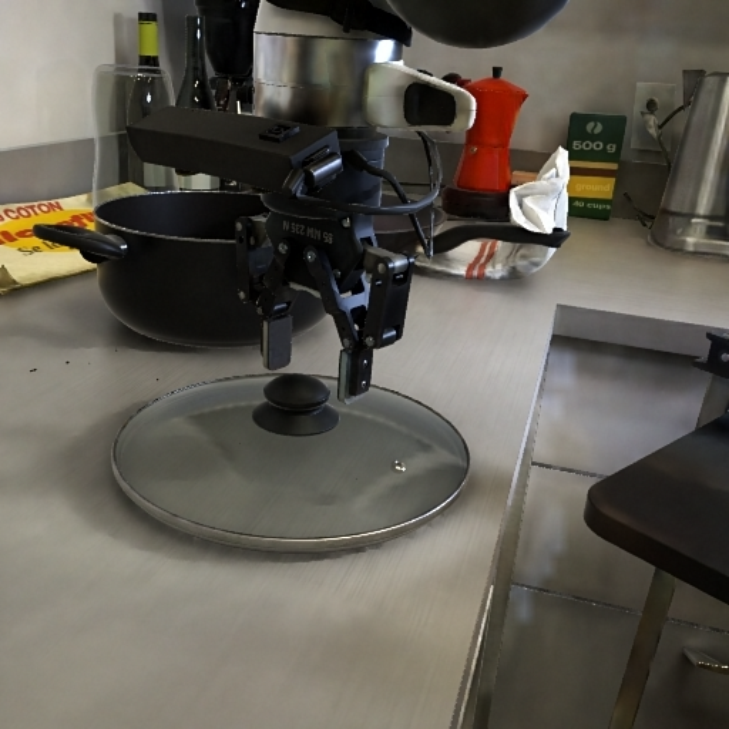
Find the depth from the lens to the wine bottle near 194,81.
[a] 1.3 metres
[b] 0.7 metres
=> a
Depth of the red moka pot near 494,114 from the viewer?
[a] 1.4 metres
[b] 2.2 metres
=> a
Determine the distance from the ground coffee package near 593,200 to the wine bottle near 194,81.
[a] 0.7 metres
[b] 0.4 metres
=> a
